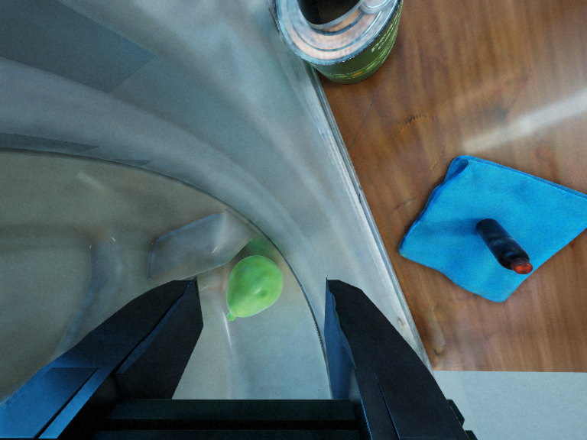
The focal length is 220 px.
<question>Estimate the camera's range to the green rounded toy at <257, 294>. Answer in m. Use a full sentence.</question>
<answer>The estimated depth of the green rounded toy at <257, 294> from the camera is 0.128 m.</answer>
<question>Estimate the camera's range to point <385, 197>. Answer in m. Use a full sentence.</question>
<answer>The estimated depth of point <385, 197> from the camera is 0.214 m.</answer>
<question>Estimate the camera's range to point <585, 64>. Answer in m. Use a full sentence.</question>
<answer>The estimated depth of point <585, 64> from the camera is 0.141 m.</answer>
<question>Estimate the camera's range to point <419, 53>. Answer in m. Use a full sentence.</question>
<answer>The estimated depth of point <419, 53> from the camera is 0.165 m.</answer>
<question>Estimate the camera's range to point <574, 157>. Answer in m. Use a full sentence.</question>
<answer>The estimated depth of point <574, 157> from the camera is 0.159 m.</answer>
